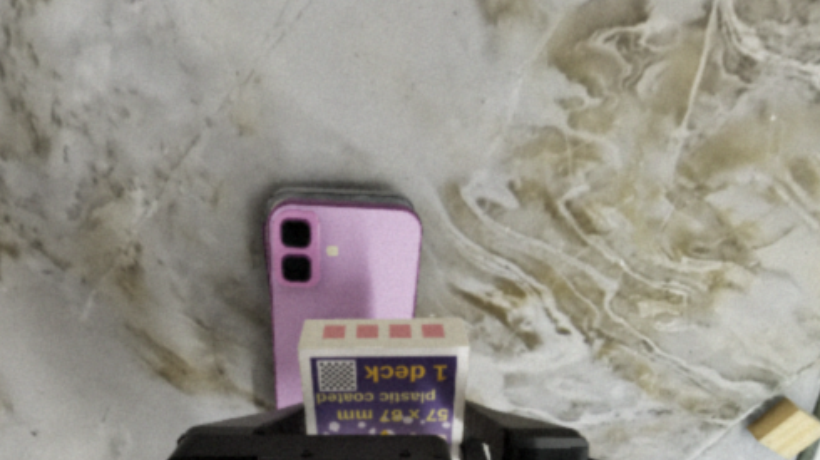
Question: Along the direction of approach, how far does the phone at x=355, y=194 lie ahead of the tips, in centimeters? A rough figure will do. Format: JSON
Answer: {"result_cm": 5}

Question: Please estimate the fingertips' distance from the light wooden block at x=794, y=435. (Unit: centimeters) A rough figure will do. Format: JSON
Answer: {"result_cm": 27}

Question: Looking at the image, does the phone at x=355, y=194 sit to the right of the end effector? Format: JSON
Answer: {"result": false}

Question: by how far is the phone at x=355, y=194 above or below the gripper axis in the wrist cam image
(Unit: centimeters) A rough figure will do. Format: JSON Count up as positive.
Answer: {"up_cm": 9}

